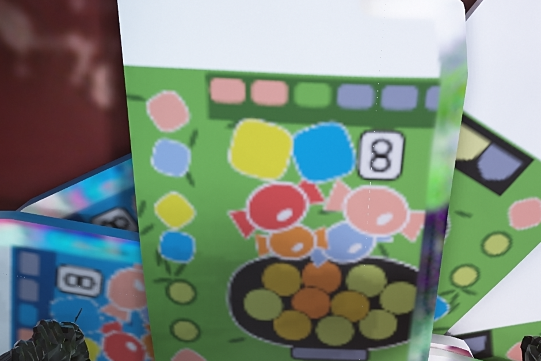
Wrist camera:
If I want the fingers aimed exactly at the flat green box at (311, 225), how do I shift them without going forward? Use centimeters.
Right by 0.3 centimetres / up by 1.6 centimetres
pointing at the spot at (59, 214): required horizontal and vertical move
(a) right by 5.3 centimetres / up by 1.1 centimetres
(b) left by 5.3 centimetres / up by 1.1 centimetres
(b) left by 5.3 centimetres / up by 1.1 centimetres
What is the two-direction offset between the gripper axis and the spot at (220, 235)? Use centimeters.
Left by 1.5 centimetres / up by 1.4 centimetres
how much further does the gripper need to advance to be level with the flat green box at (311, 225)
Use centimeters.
1.9 centimetres
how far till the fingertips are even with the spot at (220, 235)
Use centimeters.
1.8 centimetres
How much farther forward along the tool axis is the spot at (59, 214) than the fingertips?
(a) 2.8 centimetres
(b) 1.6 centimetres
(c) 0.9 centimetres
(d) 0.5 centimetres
(a) 2.8 centimetres
